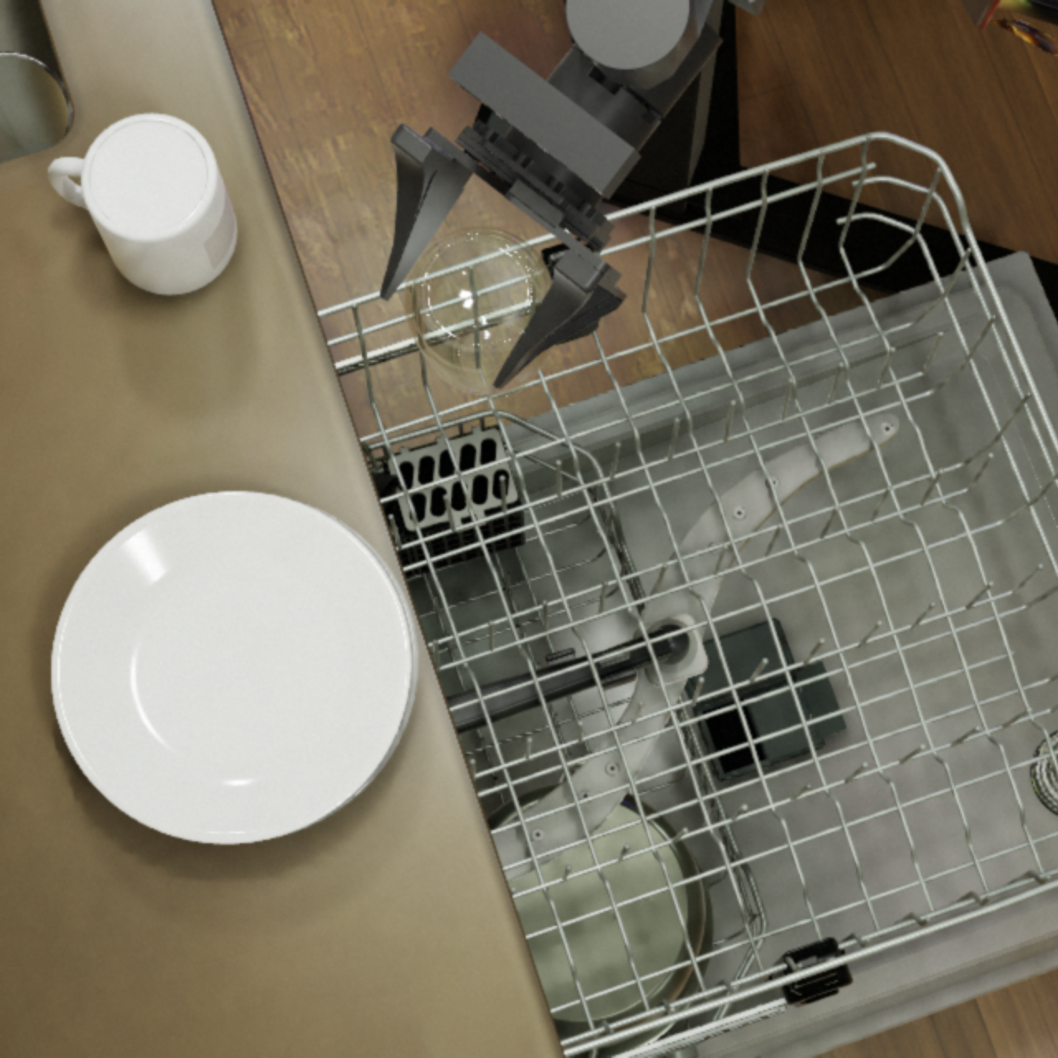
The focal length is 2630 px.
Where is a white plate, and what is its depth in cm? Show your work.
Pixel: (245, 696)
Endpoints: (51, 667), (411, 667)
Apparent span = 411 - 51 = 360 px
True span ≈ 20.4 cm
Depth = focal length × true span / apparent span = 2630 × 20.4 / 360 = 149.0 cm
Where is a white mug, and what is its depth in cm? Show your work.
Pixel: (162, 233)
Endpoints: (105, 242), (214, 155)
Apparent span = √((214 - 105)² + (242 - 155)²) = 139 px
True span ≈ 8.4 cm
Depth = focal length × true span / apparent span = 2630 × 8.4 / 139 = 158.9 cm
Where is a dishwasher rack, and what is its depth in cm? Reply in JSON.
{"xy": [681, 584], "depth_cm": 190.5}
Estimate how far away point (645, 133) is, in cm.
127.9
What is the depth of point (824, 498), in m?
2.296
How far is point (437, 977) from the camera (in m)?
1.494
